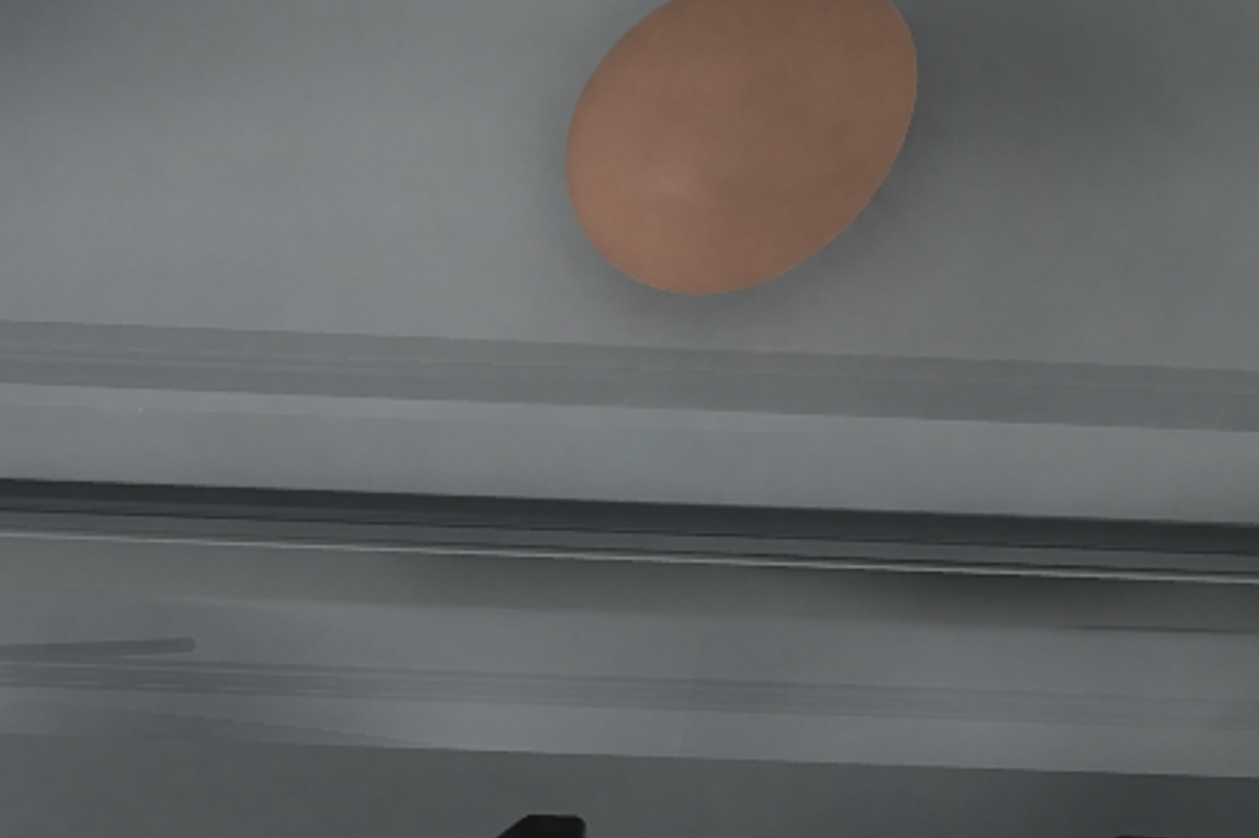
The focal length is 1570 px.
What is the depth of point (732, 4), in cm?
21.9
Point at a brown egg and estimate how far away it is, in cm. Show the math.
Pixel: (694, 111)
Edges: (583, 232), (901, 20)
Size in the image = √((901 - 583)² + (232 - 20)²) = 382 px
Physical size ≈ 5.6 cm
Depth = focal length × physical size / size in the image = 1570 × 5.6 / 382 = 23.0 cm
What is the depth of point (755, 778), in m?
0.28
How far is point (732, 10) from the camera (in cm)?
21.9
